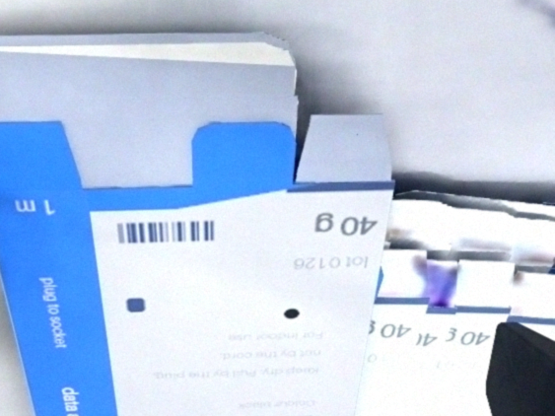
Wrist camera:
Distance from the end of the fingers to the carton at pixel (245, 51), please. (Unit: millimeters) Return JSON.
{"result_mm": 54}

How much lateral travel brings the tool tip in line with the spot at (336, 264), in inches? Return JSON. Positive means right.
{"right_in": 1.1}

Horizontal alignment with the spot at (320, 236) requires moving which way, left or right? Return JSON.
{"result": "right"}

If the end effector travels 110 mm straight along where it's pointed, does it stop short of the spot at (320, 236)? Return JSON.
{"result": false}

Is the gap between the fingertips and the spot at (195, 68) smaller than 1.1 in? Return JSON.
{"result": false}

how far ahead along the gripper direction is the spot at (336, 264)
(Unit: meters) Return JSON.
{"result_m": 0.046}

